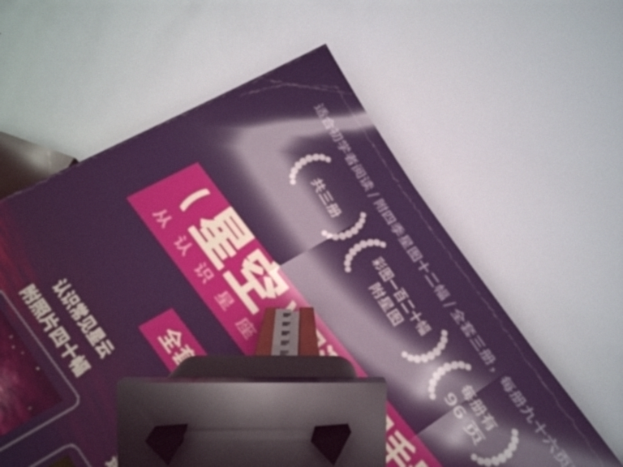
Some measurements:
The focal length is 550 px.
The camera is separated from pixel (395,370) by 0.158 m.
Comparing pixel (554,162) and pixel (612,366), the smaller distance from the camera belongs to pixel (612,366).
The z-distance from the camera to pixel (547,56) is 0.217 m.
How much farther pixel (287,60) is than pixel (274,263) from the camera: 0.051 m.
The camera sees pixel (217,53) at a depth of 0.219 m.
A string stretched from pixel (547,56) to pixel (395,370) would measure 0.142 m.
